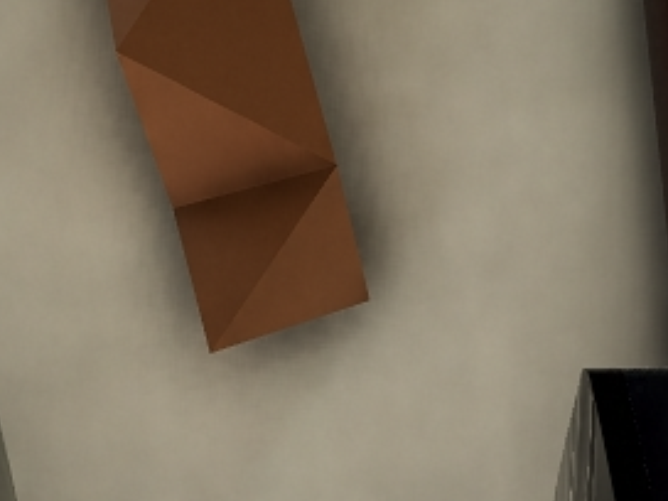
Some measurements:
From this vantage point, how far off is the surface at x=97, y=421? Around 7.0 in.
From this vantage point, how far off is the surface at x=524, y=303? Around 7.1 in.
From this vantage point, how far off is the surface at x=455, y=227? Around 7.1 in.
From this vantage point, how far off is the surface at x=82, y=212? Around 7.0 in.
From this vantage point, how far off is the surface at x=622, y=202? Around 7.1 in.
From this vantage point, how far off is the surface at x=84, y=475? Around 7.0 in.
